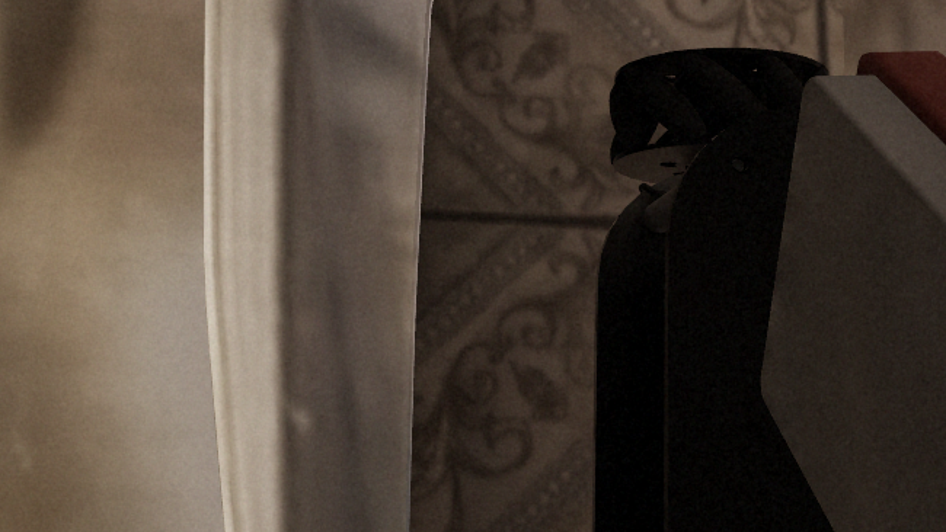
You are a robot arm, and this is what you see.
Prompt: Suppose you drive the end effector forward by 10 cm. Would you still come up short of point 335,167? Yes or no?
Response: no

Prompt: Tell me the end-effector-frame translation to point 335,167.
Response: right by 0.4 cm, then down by 2.3 cm, then forward by 5.6 cm

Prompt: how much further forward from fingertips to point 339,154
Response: approximately 5.6 cm

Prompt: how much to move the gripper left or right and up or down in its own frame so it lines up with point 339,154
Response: right by 0.4 cm, then down by 2.2 cm

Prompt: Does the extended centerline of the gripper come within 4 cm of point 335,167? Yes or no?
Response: yes

